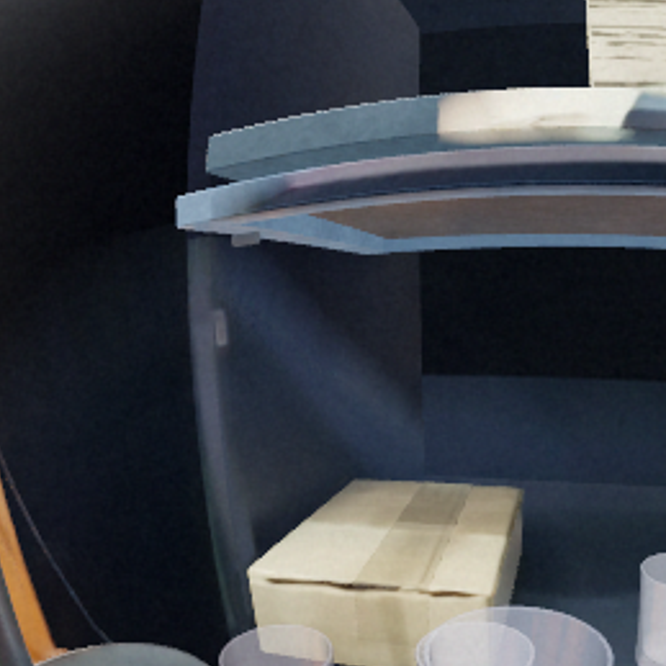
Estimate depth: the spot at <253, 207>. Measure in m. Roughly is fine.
Depth: 0.29 metres.
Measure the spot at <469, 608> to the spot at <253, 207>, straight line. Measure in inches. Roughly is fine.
Straight line: 10 inches.
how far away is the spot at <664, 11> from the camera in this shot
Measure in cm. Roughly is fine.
The spot at <664, 11> sits about 24 centimetres away.
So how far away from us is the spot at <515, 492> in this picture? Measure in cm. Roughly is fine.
Roughly 46 centimetres from the viewpoint.
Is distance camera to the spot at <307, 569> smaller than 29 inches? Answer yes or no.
yes
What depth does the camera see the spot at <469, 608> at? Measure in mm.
289 millimetres from the camera.
